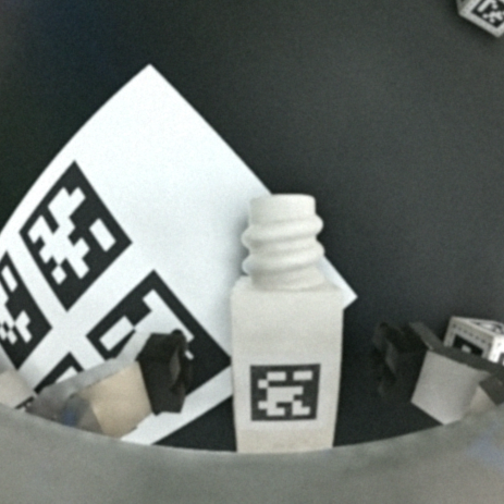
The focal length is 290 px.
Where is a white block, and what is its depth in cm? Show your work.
Pixel: (284, 388)
Edges: (229, 323), (341, 323)
Span in pixels = 341 - 229 = 112 px
Physical span ~ 3.0 cm
Depth = focal length * physical span / span in pixels = 290 * 3.0 / 112 = 7.8 cm
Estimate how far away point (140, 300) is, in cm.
10.7
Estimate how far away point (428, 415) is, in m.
0.102
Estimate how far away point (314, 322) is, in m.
0.073
